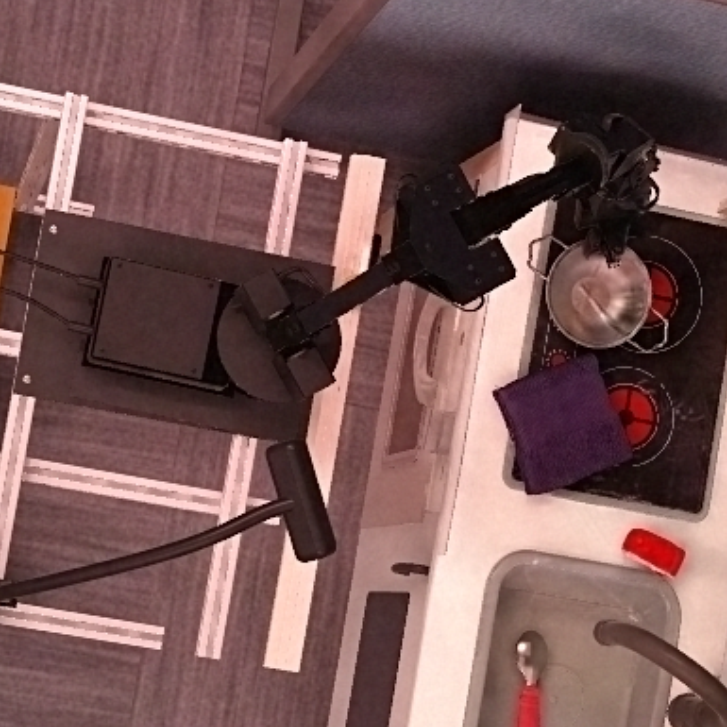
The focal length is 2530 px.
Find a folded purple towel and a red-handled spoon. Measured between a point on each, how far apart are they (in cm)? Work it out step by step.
Folded purple towel: at (578, 418), depth ≈ 225.8 cm
Red-handled spoon: at (535, 656), depth ≈ 231.7 cm
Difference across the image ≈ 21.9 cm
Depth difference = 231.7 - 225.8 = 5.9 cm
Total distance = √(difference across the image² + depth difference²) = √(21.9² + 5.9²) = 22.7 cm
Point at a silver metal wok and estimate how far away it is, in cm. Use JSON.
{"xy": [597, 291], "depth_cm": 228.4}
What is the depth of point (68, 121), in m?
2.184
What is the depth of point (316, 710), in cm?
286.5
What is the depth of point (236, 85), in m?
2.863
